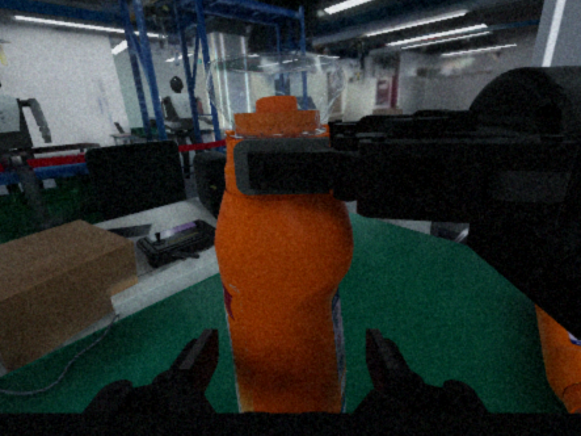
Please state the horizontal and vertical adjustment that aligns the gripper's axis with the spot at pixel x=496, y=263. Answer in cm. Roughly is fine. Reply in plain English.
The alignment correction needed for the spot at pixel x=496, y=263 in the gripper's frame is 13 centimetres to the right and 4 centimetres up.

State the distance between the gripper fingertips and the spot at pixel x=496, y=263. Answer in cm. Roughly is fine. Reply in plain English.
Measured from the fingertips, the spot at pixel x=496, y=263 is 13 centimetres away.

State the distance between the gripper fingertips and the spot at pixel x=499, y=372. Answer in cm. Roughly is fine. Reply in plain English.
Measured from the fingertips, the spot at pixel x=499, y=372 is 40 centimetres away.

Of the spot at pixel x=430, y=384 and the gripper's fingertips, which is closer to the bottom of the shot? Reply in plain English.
The spot at pixel x=430, y=384 is nearer the bottom of the shot than the gripper's fingertips.

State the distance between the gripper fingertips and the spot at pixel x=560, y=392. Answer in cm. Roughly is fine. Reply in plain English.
Measured from the fingertips, the spot at pixel x=560, y=392 is 38 centimetres away.

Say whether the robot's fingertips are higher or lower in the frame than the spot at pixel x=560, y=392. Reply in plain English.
In the frame, the robot's fingertips appear higher than the spot at pixel x=560, y=392.

